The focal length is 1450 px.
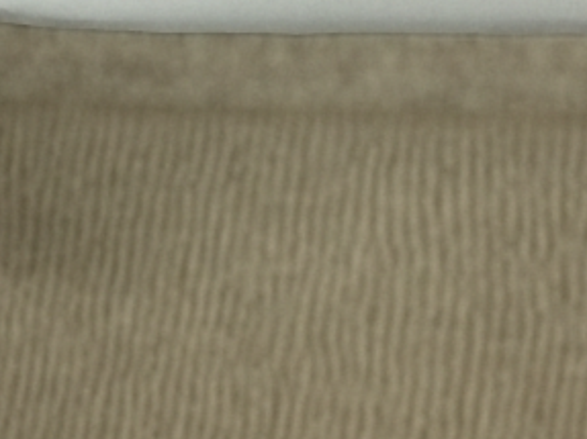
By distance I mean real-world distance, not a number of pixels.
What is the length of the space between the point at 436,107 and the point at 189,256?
0.038 meters

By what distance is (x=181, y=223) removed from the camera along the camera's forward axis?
0.638ft

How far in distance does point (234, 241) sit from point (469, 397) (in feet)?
0.120

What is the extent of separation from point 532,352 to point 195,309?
0.145ft

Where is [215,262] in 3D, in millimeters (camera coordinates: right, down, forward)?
(-10, 6, 194)

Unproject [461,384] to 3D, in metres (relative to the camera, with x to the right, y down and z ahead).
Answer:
(0.021, 0.021, 0.188)

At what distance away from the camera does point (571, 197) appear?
0.615 ft

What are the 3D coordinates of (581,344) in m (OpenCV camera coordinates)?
(0.037, 0.016, 0.187)

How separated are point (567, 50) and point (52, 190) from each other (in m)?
0.071

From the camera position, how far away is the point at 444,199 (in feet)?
0.622

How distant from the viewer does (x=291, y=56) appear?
19.4cm

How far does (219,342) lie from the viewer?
19.3 cm

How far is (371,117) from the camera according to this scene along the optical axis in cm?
19.2

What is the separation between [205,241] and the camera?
19.4cm

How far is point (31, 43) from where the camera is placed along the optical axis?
19.9 cm

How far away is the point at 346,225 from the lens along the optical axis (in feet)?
0.627
